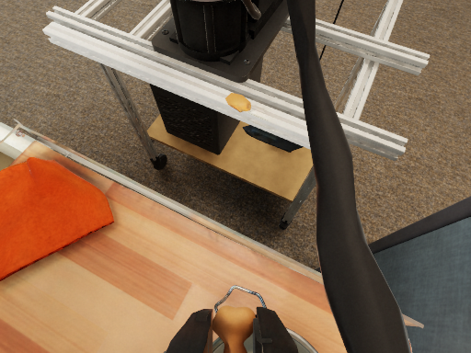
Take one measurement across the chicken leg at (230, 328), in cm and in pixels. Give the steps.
Actual span ≈ 2.1 cm
Edges: (212, 328), (252, 330)
Span in the image = √((252 - 212)² + (330 - 328)²) = 40 px
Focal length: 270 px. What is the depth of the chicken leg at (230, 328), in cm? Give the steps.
Depth = focal length × actual span / span in the image = 270 × 2.1 / 40 = 14.2 cm
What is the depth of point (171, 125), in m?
0.672
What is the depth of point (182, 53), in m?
0.332
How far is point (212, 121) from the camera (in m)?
0.571
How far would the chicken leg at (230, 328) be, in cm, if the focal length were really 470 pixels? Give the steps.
Depth = focal length × actual span / span in the image = 470 × 2.1 / 40 = 24.7 cm
